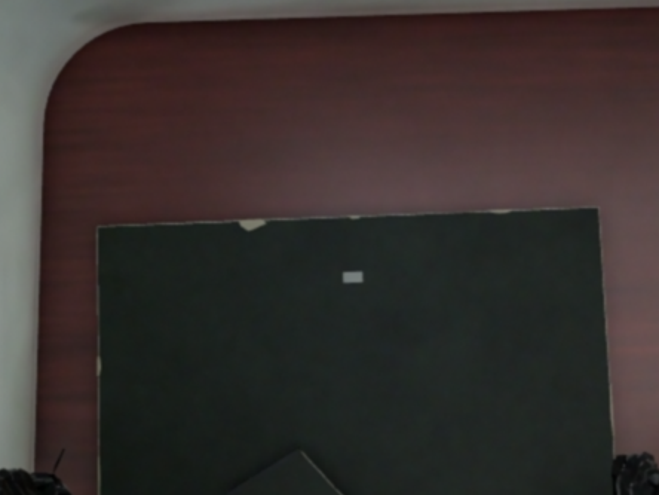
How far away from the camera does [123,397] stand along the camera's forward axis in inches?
14.42

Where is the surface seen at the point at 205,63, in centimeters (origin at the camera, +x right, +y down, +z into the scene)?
(-5.1, -7.6, 38.6)

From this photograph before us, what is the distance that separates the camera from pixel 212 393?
0.365 meters

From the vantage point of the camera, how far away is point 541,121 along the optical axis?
0.376 meters

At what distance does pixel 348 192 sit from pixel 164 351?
0.320ft

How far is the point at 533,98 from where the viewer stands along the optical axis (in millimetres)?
377

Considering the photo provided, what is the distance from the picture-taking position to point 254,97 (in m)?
0.383

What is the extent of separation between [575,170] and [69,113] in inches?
8.22

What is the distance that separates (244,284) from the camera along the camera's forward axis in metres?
0.370

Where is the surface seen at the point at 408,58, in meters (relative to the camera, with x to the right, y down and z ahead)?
(0.033, -0.077, 0.382)

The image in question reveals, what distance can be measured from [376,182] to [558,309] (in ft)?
0.292

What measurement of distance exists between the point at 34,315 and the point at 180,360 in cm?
6.2

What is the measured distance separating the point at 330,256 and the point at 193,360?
0.068 m

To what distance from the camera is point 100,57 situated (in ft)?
1.273

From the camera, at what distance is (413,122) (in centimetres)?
37.9

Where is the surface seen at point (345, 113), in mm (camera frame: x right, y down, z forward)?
(6, -55, 380)

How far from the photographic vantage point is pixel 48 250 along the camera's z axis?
1.242ft

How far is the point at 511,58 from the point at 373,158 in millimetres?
70
